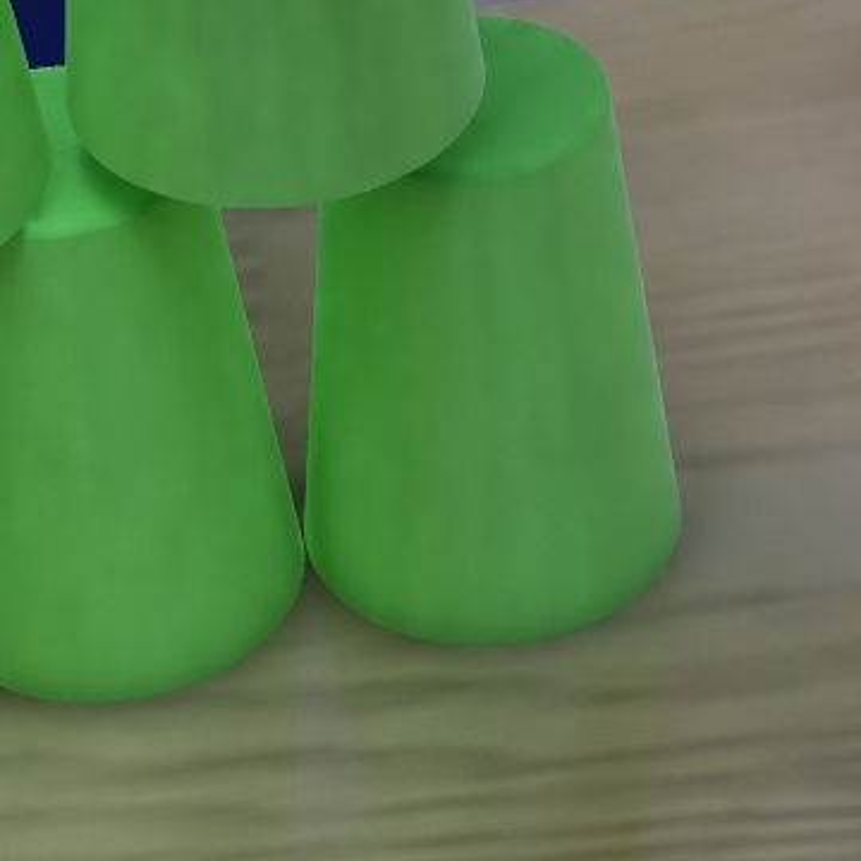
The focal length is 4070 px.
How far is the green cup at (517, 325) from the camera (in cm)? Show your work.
Real size ≈ 5.3 cm
Edge pixels: (311, 361), (645, 304)
Size in the image = √((645 − 311)² + (361 − 304)²) = 339 px
Distance from the camera = focal length × real size / size in the image = 4070 × 5.3 / 339 = 63.6 cm
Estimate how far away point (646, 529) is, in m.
0.65
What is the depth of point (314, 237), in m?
0.72
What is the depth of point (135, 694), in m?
0.63
